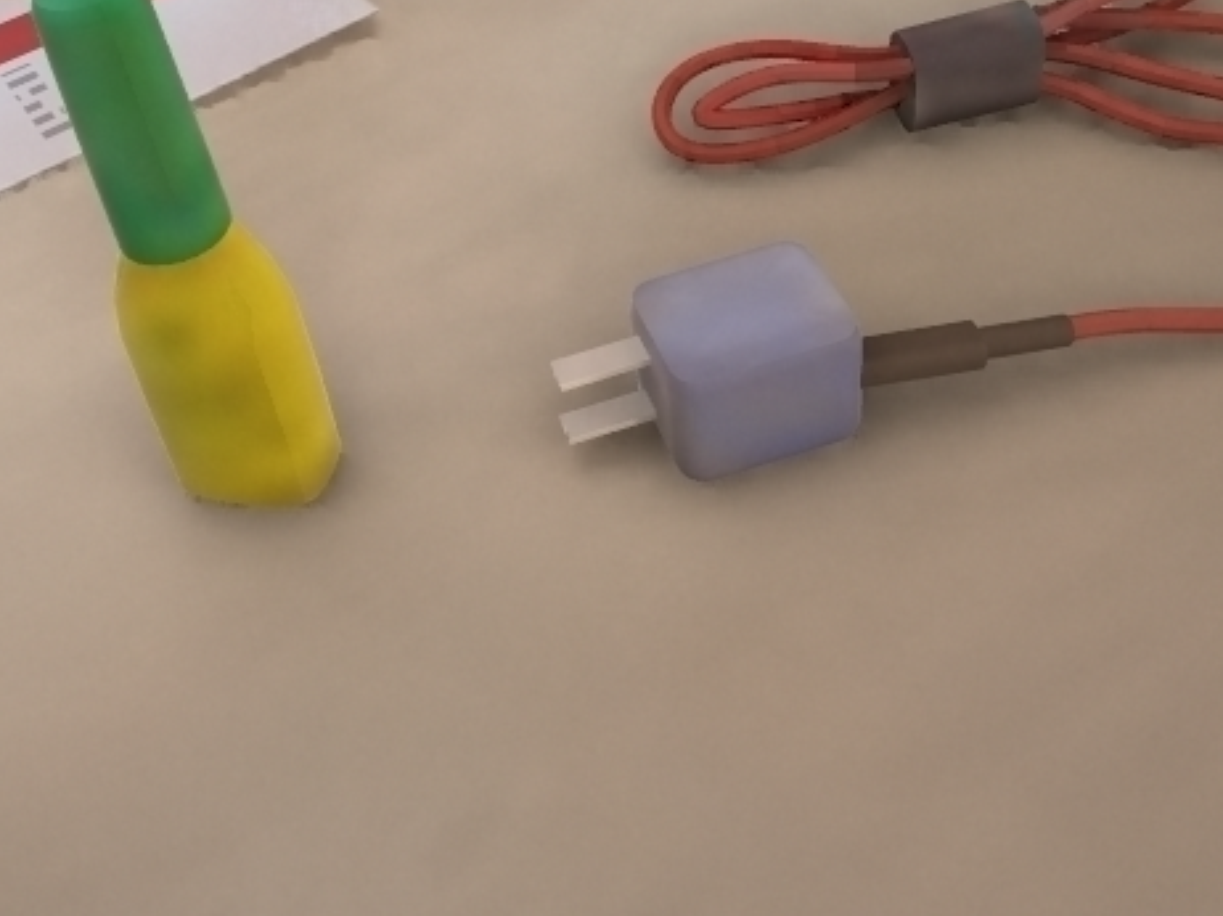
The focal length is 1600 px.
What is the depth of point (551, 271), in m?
0.313
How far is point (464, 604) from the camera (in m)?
0.256
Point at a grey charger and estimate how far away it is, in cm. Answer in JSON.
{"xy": [713, 390], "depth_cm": 25.2}
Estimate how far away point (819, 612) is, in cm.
24.4
